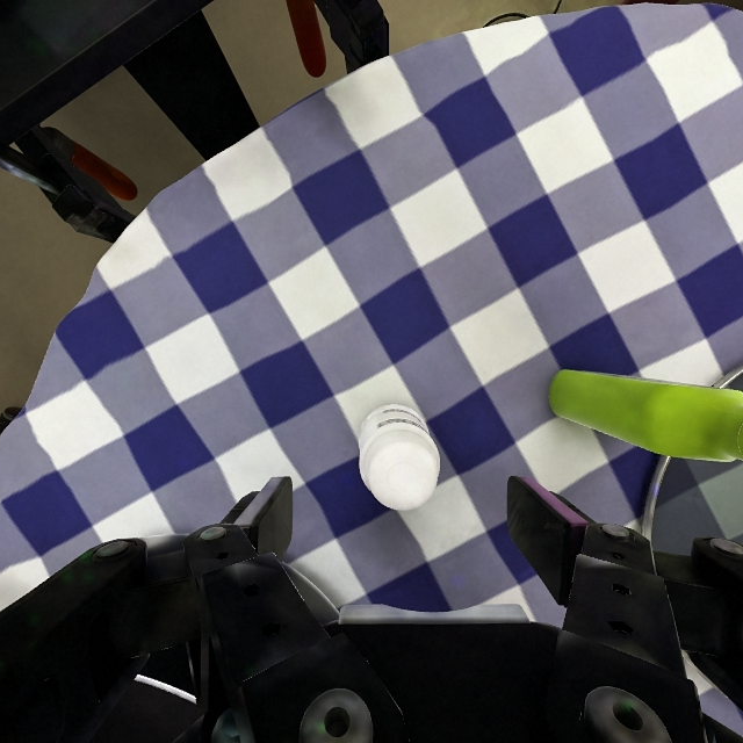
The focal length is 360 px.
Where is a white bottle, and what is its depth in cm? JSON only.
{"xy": [403, 454], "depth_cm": 15.4}
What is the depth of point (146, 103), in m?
0.935
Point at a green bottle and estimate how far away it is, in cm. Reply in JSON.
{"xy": [581, 401], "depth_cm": 18.7}
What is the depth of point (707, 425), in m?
0.129
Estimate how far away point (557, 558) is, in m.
0.090
